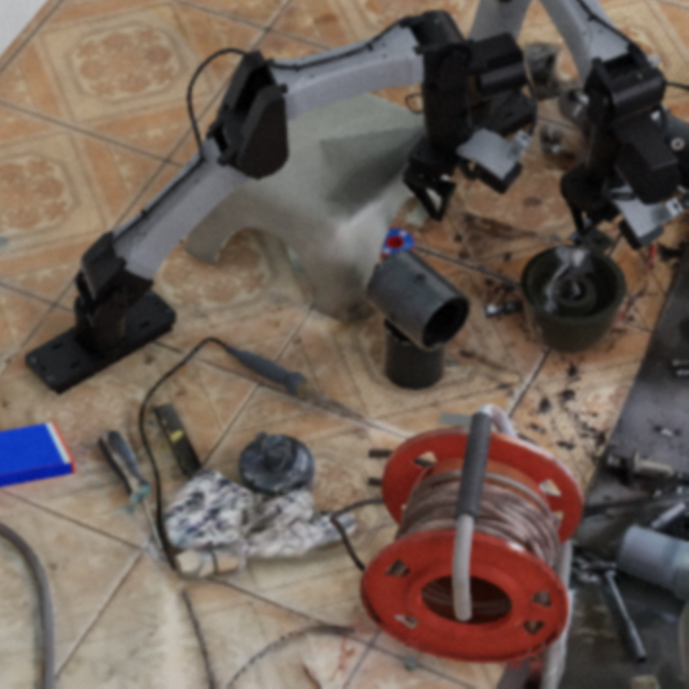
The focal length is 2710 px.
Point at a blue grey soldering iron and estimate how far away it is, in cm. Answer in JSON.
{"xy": [278, 377], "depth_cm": 341.5}
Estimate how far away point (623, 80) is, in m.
3.206
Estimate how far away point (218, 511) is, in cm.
326.2
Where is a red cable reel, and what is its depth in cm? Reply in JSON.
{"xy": [441, 554], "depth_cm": 294.9}
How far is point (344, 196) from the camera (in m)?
3.434
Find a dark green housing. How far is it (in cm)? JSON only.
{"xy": [557, 299], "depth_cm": 339.9}
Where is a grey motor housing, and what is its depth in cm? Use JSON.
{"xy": [435, 315], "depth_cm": 335.4}
